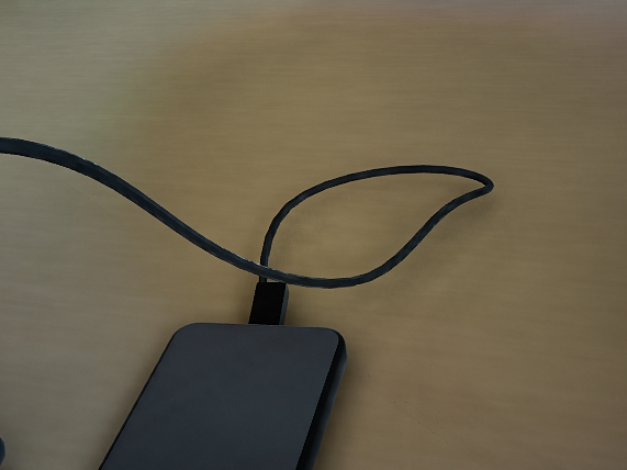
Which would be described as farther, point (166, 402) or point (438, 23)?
point (438, 23)

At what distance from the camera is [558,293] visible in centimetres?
34.9

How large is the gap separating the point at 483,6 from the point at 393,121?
0.152m

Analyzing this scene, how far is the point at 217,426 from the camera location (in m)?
0.300

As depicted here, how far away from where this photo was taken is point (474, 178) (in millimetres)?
393

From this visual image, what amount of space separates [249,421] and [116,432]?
0.049 meters

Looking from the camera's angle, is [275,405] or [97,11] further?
[97,11]

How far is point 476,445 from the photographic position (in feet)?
0.961

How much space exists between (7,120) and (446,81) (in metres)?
0.241

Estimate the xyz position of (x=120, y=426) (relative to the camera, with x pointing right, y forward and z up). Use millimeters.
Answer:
(-63, 321, -62)

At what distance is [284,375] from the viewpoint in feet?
1.037

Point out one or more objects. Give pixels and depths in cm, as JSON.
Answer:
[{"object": "black cable", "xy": [273, 299], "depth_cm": 35.1}]

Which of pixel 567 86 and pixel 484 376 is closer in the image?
pixel 484 376

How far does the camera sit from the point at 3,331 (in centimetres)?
37.6

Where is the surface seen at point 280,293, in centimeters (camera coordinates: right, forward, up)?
(-1.2, 35.3, -2.1)

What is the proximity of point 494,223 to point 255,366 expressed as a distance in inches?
4.87

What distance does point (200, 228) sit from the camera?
420mm

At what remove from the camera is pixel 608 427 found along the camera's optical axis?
0.292 meters
